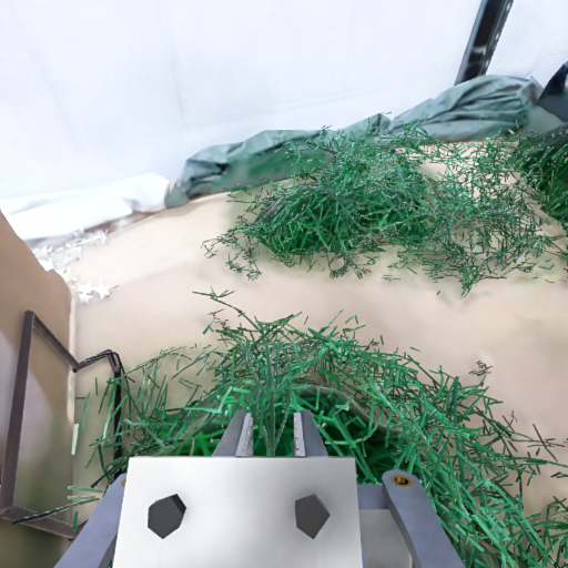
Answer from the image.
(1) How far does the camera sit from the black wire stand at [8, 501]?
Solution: About 188 mm
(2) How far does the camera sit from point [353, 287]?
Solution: About 430 mm
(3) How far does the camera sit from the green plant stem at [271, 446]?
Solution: About 155 mm
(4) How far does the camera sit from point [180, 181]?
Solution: About 532 mm
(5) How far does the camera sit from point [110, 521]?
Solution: About 82 mm
